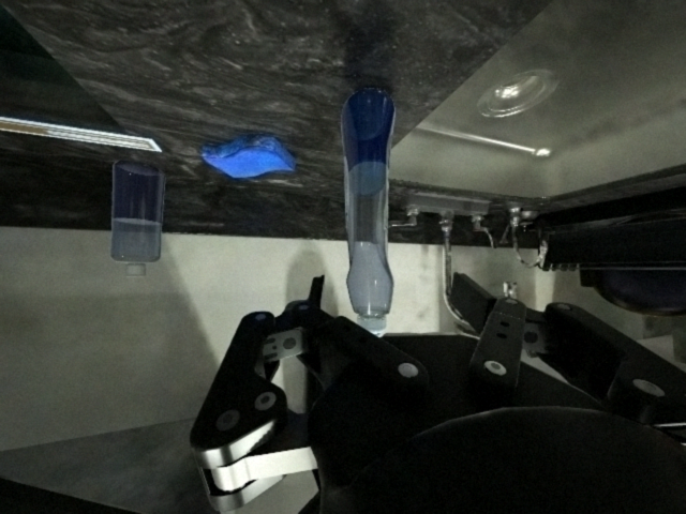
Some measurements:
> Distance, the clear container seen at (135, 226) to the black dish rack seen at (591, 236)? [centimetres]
99.7 centimetres
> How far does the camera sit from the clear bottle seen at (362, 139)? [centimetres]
21.3 centimetres
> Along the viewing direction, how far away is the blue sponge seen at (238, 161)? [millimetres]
329 millimetres
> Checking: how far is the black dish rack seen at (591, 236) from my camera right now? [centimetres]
61.7 centimetres
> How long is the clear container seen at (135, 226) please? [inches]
6.3 inches
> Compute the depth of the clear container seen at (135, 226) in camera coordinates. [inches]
14.6 inches
